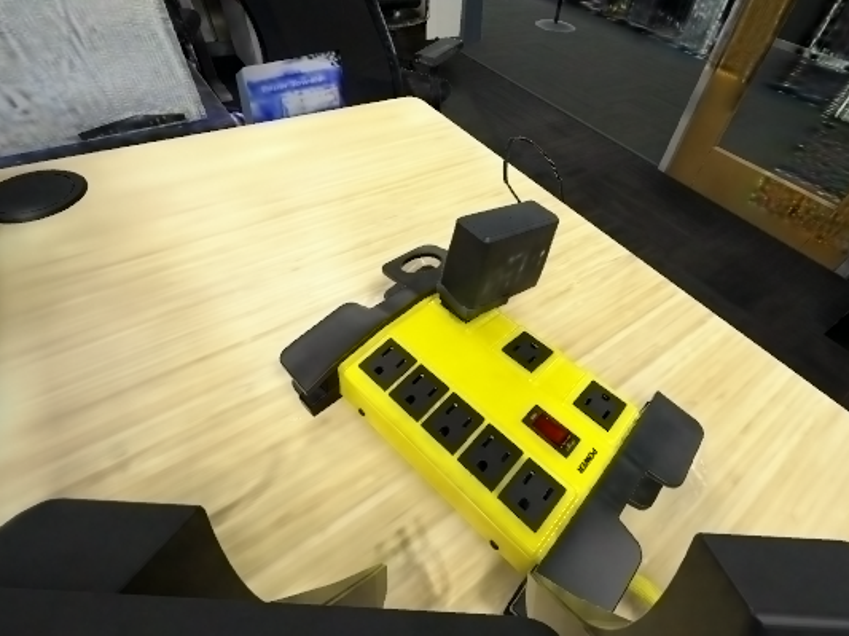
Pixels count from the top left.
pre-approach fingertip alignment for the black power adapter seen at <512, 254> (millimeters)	27 right, 83 up
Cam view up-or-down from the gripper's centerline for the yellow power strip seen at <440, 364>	up
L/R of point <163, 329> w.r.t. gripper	left
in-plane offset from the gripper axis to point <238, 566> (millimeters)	120 left, 65 down
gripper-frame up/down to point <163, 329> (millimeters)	22 up
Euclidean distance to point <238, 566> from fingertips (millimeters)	148
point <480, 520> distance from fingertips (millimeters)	87
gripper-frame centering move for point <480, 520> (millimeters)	8 right, 47 down
